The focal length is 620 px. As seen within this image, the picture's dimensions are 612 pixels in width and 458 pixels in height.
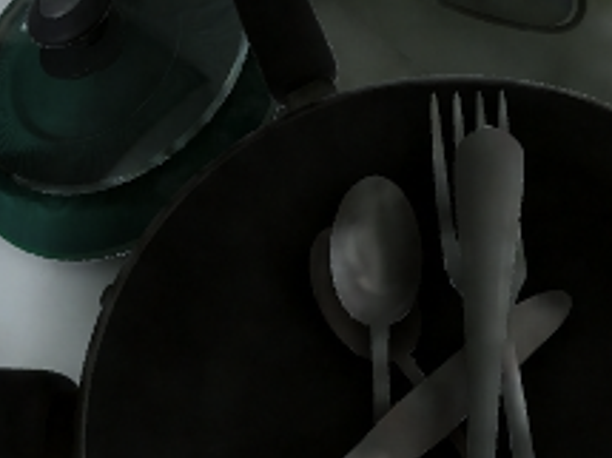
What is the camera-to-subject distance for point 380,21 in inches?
13.10

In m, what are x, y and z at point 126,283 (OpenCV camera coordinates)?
(-0.051, 0.015, 0.170)

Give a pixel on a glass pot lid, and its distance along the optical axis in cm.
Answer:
(138, 27), 32.2 cm

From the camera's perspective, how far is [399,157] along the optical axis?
19.9 centimetres

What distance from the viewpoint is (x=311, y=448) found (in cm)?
18.2

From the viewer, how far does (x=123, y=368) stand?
169 mm

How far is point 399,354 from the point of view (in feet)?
0.60

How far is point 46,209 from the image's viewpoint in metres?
0.33

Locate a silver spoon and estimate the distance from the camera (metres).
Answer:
[357, 263], 0.197 metres

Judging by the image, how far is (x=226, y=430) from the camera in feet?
0.61

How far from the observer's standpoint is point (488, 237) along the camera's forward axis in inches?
5.77

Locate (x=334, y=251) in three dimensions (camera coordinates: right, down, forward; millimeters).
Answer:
(9, 7, 196)
